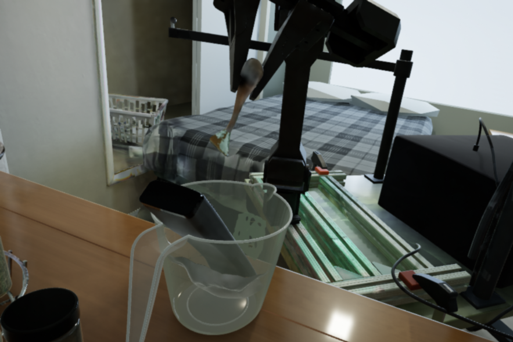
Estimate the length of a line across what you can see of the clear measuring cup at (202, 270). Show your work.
Physical size ≈ 12.9 cm
Edges: (129, 266), (272, 274)
Size in the image = √((272 - 129)² + (274 - 266)²) = 143 px
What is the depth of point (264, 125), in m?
2.132
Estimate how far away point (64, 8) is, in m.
1.467
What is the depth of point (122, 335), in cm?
34.4
